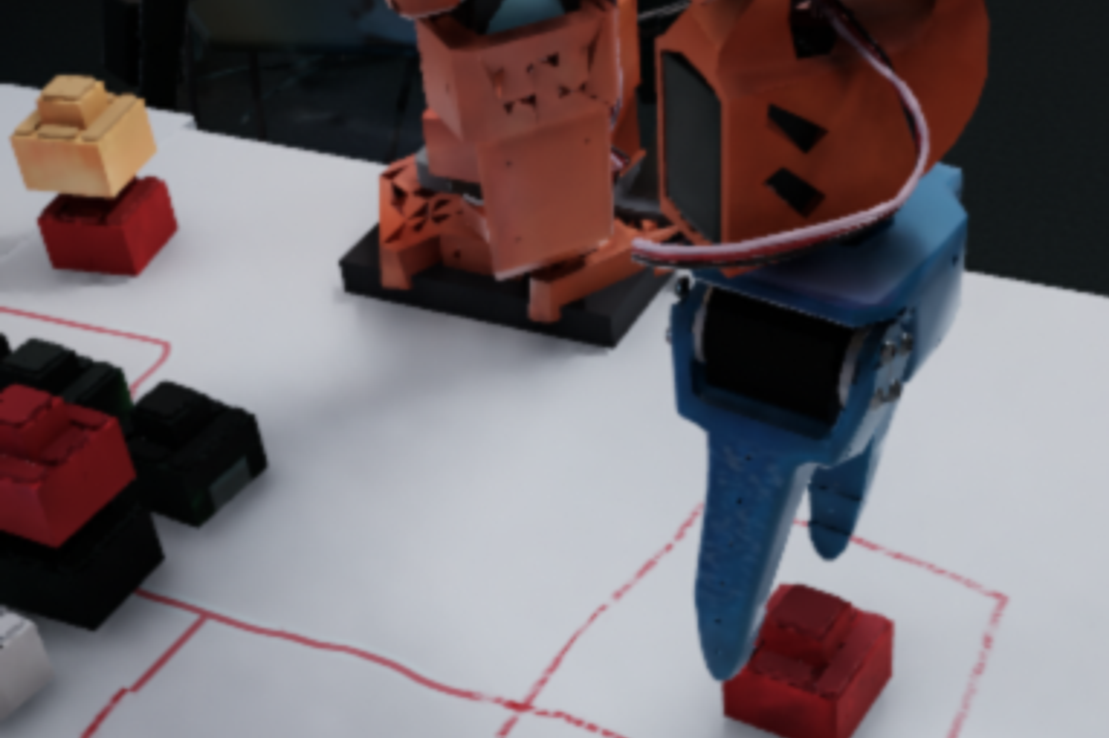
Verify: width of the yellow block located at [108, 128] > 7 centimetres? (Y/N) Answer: N
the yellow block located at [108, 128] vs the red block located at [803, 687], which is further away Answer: the yellow block
